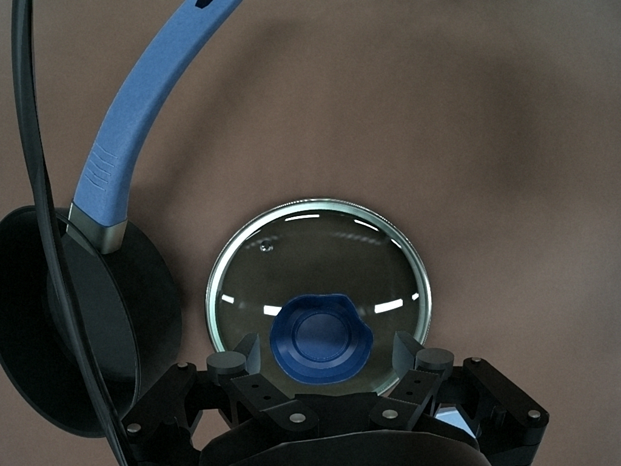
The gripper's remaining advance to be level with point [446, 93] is 1.9 inches.
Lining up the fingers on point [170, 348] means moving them 4.3 inches left and 0.6 inches down.
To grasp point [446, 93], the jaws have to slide right.
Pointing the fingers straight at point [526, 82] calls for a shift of 7.7 inches right and 8.2 inches up.
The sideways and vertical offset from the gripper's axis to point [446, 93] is 4.0 inches right and 7.1 inches up.
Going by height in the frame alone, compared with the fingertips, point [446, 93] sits higher.
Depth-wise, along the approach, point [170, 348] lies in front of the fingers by 0.6 inches.
